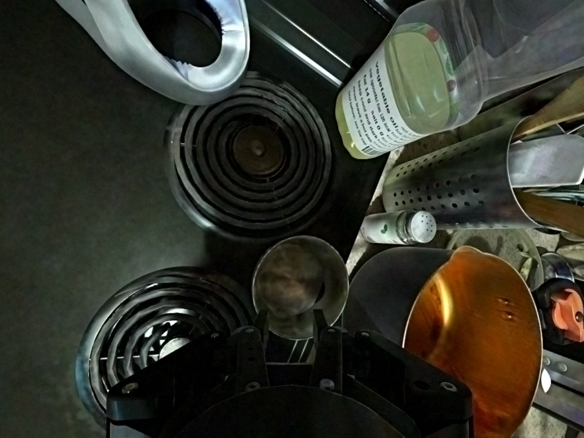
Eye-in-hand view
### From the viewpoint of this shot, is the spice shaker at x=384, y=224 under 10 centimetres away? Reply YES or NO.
NO.

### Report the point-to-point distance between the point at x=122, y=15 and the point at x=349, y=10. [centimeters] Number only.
24.5

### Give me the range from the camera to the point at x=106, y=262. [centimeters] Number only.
23.8

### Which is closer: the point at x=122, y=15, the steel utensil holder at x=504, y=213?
point at x=122, y=15

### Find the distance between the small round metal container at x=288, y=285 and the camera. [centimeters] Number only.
29.1

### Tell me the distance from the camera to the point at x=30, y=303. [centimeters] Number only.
21.9

